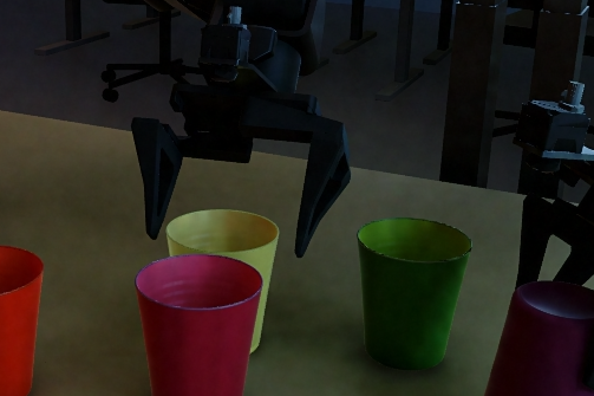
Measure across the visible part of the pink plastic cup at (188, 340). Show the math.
Actual size ≈ 6.4 cm
Endpoints: (144, 340), (252, 340)
Apparent size = 252 - 144 = 108 px
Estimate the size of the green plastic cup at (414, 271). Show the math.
Actual size ≈ 10.6 cm
Endpoints: (414, 218), (414, 371)
Apparent size = 371 - 218 = 153 px
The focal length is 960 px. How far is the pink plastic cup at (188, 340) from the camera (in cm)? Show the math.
Depth = focal length × actual size / apparent size = 960 × 6.4 / 108 = 56.9 cm
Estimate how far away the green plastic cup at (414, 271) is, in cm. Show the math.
Depth = focal length × actual size / apparent size = 960 × 10.6 / 153 = 66.5 cm
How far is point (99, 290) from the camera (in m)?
0.75
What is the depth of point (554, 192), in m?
1.12
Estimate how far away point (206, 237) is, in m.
0.68
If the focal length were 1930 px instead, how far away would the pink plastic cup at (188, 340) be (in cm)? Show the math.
Depth = focal length × actual size / apparent size = 1930 × 6.4 / 108 = 114.4 cm
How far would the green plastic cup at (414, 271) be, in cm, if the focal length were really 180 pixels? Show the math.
Depth = focal length × actual size / apparent size = 180 × 10.6 / 153 = 12.5 cm
